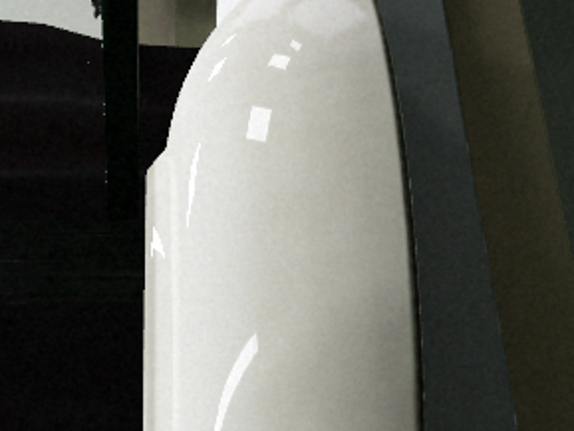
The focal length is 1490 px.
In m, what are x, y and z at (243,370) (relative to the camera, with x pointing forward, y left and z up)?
(0.177, 0.005, -0.018)

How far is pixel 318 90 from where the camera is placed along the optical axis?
0.19m

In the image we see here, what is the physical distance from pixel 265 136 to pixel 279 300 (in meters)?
0.03

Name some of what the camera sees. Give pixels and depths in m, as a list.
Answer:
- white plate (253,364): 0.176 m

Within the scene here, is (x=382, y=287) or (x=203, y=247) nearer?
(x=382, y=287)

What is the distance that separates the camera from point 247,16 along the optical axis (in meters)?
0.22

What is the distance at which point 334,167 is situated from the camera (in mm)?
181

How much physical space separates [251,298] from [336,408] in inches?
0.76

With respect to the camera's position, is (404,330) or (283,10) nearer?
(404,330)

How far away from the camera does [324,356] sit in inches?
6.69

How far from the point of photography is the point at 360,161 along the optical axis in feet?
0.59

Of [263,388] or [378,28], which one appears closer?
[263,388]

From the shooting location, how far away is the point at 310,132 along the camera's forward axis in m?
0.19

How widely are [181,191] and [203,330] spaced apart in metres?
0.03

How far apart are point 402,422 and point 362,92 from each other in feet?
0.15

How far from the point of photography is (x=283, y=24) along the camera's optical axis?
20.8 cm

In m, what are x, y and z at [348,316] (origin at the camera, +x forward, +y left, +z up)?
(0.171, -0.007, -0.012)

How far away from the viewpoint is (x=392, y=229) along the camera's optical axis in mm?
174
